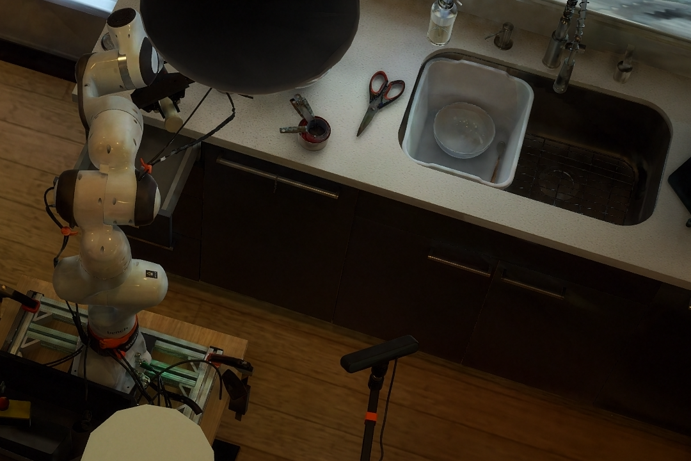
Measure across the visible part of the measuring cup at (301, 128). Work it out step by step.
Actual span ≈ 12.4 cm
Edges: (279, 128), (326, 128)
Apparent span = 326 - 279 = 47 px
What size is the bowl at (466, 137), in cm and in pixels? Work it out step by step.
Actual span ≈ 16.7 cm
Edges: (433, 130), (495, 130)
Apparent span = 495 - 433 = 62 px
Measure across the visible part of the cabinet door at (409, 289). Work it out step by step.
Actual span ≈ 39.8 cm
Edges: (342, 269), (479, 311)
Apparent span = sqrt((479 - 342)^2 + (311 - 269)^2) = 143 px
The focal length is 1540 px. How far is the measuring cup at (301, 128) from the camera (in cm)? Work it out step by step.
Distance from the camera = focal length * actual span / apparent span = 1540 * 12.4 / 47 = 406.3 cm
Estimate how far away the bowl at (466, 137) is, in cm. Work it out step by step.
Distance from the camera = focal length * actual span / apparent span = 1540 * 16.7 / 62 = 414.8 cm
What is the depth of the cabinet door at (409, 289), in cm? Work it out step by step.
Distance from the camera = focal length * actual span / apparent span = 1540 * 39.8 / 143 = 428.6 cm
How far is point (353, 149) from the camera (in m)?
3.942
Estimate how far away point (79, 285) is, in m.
3.371
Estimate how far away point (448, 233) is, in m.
3.996
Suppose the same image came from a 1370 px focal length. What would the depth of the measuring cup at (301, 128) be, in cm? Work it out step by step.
Distance from the camera = focal length * actual span / apparent span = 1370 * 12.4 / 47 = 361.4 cm
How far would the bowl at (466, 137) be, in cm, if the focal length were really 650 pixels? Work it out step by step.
Distance from the camera = focal length * actual span / apparent span = 650 * 16.7 / 62 = 175.1 cm
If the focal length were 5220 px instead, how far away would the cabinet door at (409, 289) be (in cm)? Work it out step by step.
Distance from the camera = focal length * actual span / apparent span = 5220 * 39.8 / 143 = 1452.8 cm
